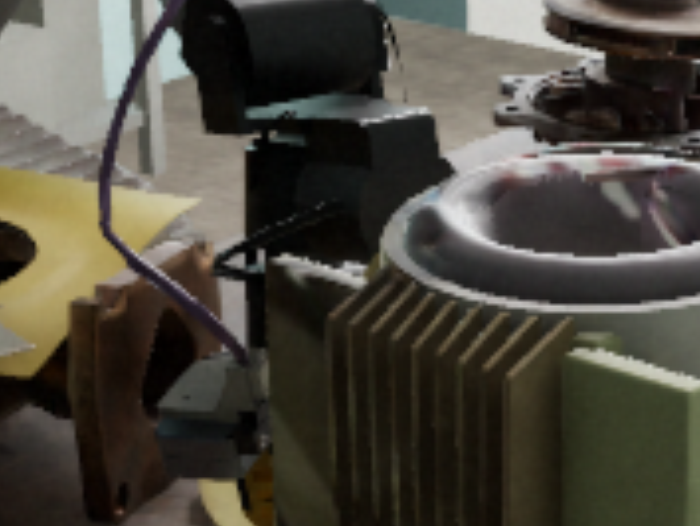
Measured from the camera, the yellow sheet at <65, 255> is 150.5cm away.
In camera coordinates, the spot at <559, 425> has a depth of 113.4cm.
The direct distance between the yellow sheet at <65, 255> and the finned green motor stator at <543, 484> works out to 44.1cm.
